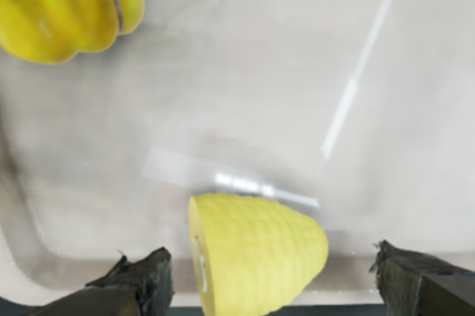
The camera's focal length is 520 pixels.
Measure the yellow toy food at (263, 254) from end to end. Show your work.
Physical span ≈ 3.8 cm
Endpoints: (193, 265), (328, 245)
Span in pixels = √((328 - 193)² + (265 - 245)²) = 136 px
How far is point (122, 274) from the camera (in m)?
0.120
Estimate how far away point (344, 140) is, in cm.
14.9
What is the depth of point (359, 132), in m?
0.148
